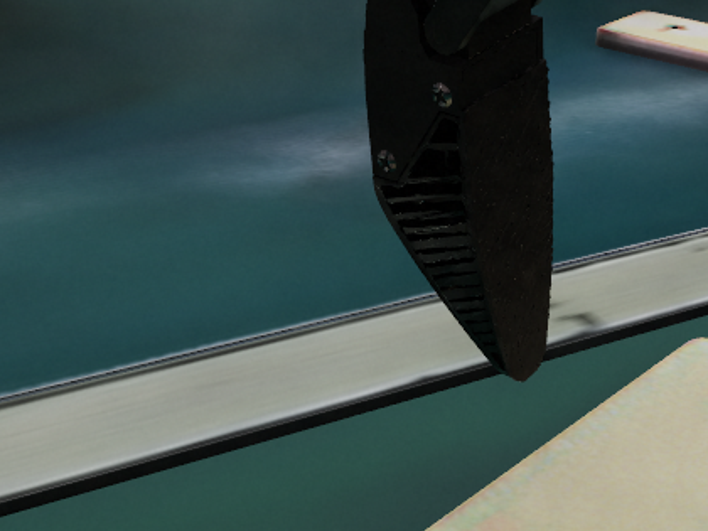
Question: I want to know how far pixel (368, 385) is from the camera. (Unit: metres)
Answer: 0.296 metres

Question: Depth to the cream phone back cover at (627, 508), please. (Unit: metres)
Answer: 0.242 metres

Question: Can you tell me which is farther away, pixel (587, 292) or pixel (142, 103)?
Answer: pixel (142, 103)

